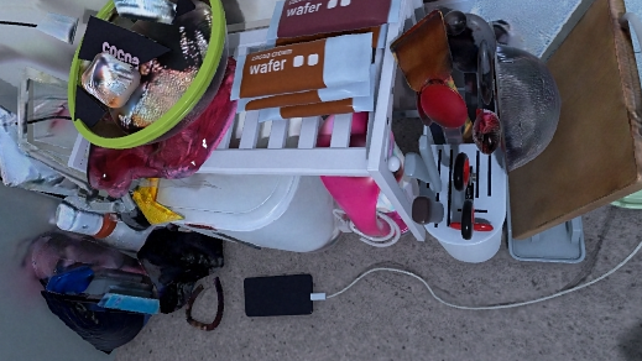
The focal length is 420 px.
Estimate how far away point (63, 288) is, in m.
0.76
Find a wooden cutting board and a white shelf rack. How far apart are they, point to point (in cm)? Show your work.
Wooden cutting board: at (596, 62), depth ≈ 44.8 cm
White shelf rack: at (270, 157), depth ≈ 51.6 cm
Gap across the image ≈ 36.3 cm
Depth gap = 51.6 − 44.8 = 6.8 cm
Straight-line distance = √(gap across the image² + depth gap²) = √(36.3² + 6.8²) = 36.9 cm
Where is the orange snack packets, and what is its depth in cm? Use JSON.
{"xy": [288, 76], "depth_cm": 45.9}
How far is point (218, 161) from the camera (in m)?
0.55
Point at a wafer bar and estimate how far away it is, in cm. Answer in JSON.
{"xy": [353, 4], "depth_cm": 48.1}
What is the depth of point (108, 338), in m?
0.84
